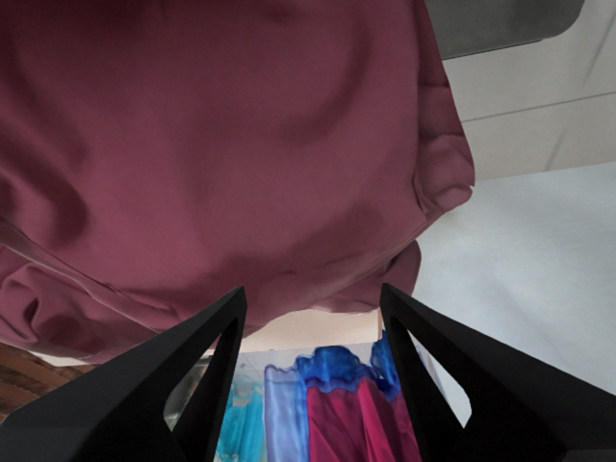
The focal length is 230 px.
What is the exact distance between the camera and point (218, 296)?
20.5 centimetres

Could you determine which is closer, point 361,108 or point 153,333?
point 361,108

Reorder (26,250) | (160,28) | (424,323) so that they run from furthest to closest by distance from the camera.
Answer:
(26,250) > (160,28) > (424,323)

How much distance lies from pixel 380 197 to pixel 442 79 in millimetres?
78

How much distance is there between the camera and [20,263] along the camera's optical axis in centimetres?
23.9

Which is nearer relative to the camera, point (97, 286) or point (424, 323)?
point (424, 323)

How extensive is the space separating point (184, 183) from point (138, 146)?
2.9 cm

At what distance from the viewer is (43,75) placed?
0.363 ft

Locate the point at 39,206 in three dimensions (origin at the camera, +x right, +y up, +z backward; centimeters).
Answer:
(-17.8, 1.6, -15.2)

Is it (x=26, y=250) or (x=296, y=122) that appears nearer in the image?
(x=296, y=122)

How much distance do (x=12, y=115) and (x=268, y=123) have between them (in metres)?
0.134

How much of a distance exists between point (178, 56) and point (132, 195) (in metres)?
0.090

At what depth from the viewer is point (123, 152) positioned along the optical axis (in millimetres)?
130

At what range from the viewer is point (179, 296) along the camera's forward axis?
206 millimetres

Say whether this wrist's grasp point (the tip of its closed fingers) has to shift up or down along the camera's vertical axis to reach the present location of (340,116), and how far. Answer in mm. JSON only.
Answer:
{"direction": "up", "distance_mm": 90}

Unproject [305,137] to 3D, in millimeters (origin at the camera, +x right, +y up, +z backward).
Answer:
(-1, 50, -122)

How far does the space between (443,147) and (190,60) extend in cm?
14.7

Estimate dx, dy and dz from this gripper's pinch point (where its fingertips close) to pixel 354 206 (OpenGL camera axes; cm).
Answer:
(2.8, 4.8, -3.2)

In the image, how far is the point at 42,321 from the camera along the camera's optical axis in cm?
26.7

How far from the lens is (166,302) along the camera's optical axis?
0.211m

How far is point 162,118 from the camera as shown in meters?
0.119

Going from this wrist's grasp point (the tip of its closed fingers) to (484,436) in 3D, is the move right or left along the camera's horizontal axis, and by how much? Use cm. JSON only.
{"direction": "right", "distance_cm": 3.6}

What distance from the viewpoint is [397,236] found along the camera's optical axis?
16.7 cm

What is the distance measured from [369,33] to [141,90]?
0.112 metres

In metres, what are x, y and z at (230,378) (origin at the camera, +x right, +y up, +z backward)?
(-0.032, -0.061, -0.094)

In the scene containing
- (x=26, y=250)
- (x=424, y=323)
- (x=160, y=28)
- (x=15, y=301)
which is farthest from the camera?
(x=15, y=301)

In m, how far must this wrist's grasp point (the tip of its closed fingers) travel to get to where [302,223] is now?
0.055
